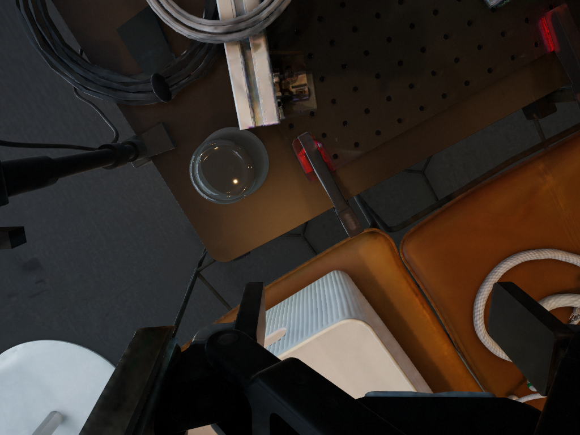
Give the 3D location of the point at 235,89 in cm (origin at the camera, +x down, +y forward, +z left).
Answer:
(-11.9, 37.6, 5.1)

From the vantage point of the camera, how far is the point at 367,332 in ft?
1.93

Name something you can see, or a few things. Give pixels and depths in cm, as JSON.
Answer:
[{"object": "grey cable coil", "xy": [218, 32], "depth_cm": 35.4}, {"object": "braided white rope", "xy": [568, 257], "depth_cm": 57.1}, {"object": "clear cylindrical container", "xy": [219, 171], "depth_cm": 36.7}]

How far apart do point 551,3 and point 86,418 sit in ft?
5.69

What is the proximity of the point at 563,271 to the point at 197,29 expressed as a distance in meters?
0.58

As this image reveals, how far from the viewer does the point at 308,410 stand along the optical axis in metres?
0.08

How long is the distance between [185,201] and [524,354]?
38.0cm

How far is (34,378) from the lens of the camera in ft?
4.69

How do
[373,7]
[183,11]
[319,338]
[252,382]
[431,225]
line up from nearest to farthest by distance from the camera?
[252,382], [183,11], [373,7], [431,225], [319,338]

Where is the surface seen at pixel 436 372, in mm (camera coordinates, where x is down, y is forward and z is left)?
(232, 603, -219)

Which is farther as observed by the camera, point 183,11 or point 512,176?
point 512,176

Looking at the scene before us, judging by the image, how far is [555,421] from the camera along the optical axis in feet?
0.24

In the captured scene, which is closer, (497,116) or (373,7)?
(373,7)

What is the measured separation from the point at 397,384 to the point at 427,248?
221mm

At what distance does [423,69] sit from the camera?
410 mm

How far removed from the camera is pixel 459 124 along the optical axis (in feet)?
1.41

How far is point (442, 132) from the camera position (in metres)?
0.43

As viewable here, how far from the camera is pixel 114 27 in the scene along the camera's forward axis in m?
0.41
